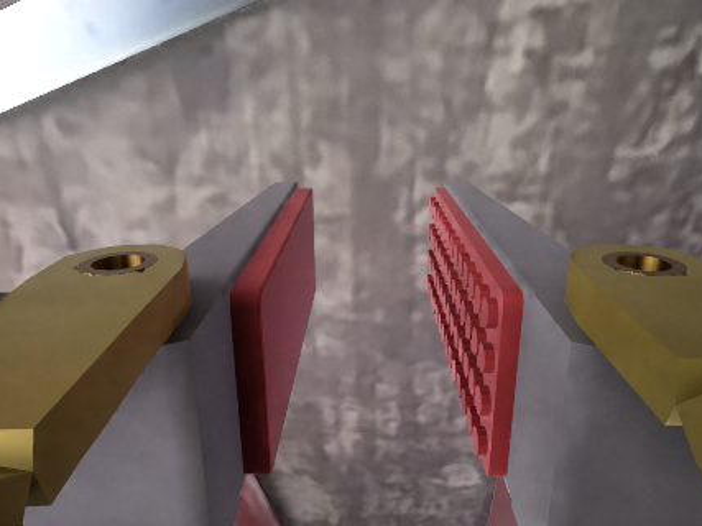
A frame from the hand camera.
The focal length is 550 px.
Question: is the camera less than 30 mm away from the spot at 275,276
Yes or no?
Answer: no

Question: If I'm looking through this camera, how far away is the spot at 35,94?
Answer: 174 mm

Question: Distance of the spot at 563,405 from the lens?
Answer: 42 mm

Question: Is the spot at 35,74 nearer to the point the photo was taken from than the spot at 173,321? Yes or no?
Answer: no

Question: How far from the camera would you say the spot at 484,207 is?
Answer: 84 mm

